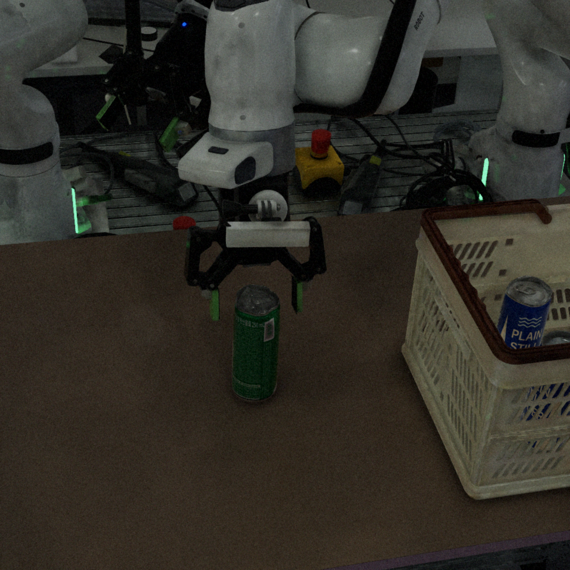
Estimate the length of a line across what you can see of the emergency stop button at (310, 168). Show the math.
Real size ≈ 8.7 cm
Endpoints: (294, 178), (337, 154)
Size in pixels = √((337 - 294)² + (178 - 154)²) = 49 px
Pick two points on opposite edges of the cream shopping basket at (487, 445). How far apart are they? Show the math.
Real size ≈ 32.6 cm
Endpoints: (485, 202), (485, 498)
Size in pixels = 498 - 202 = 296 px
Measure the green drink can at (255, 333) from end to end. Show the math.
Real size ≈ 13.9 cm
Endpoints: (254, 402), (257, 285)
Size in pixels = √((257 - 254)² + (402 - 285)²) = 117 px
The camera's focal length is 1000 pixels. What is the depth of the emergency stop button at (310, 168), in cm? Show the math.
Distance = focal length × real size / size in pixels = 1000 × 8.7 / 49 = 177.6 cm
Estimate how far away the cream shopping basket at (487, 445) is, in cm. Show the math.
Distance = focal length × real size / size in pixels = 1000 × 32.6 / 296 = 110.1 cm
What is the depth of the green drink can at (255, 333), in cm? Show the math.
Distance = focal length × real size / size in pixels = 1000 × 13.9 / 117 = 118.8 cm
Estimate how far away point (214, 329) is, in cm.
125.9
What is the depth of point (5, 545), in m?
0.986
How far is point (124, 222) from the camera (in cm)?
164.7
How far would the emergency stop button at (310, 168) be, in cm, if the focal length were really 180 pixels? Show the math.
Distance = focal length × real size / size in pixels = 180 × 8.7 / 49 = 32.0 cm
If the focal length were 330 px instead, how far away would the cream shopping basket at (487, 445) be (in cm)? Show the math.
Distance = focal length × real size / size in pixels = 330 × 32.6 / 296 = 36.3 cm
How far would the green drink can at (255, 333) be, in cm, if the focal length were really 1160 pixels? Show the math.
Distance = focal length × real size / size in pixels = 1160 × 13.9 / 117 = 137.8 cm
